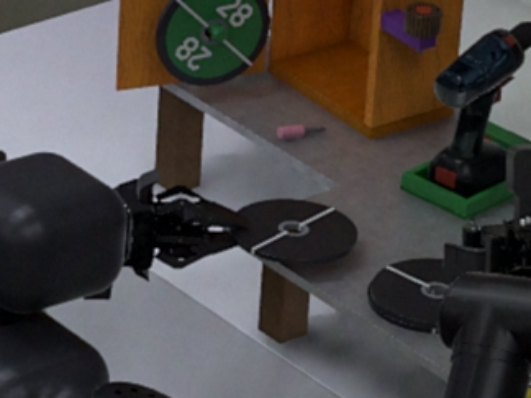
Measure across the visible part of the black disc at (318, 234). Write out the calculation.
Physical span ≈ 11.8 cm
Edge pixels: (249, 226), (357, 239)
Apparent span = √((357 − 249)² + (239 − 226)²) = 109 px
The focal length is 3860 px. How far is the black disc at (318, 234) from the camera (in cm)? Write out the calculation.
Depth = focal length × physical span ÷ apparent span = 3860 × 11.8 ÷ 109 = 417.9 cm
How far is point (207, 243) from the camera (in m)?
4.179
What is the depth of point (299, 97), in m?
4.523
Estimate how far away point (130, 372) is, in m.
4.552
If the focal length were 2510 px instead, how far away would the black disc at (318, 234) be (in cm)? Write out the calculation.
Depth = focal length × physical span ÷ apparent span = 2510 × 11.8 ÷ 109 = 271.7 cm
